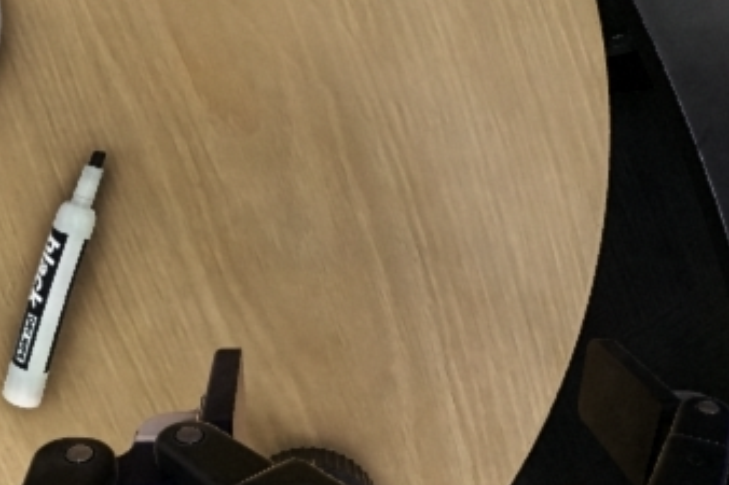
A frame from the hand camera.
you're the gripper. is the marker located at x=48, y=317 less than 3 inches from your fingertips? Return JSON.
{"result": false}
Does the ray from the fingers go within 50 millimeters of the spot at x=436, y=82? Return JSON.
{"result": false}
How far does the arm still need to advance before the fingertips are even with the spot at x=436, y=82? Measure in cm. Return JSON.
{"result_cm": 12.2}
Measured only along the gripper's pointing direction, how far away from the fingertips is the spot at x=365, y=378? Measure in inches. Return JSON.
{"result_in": 4.1}
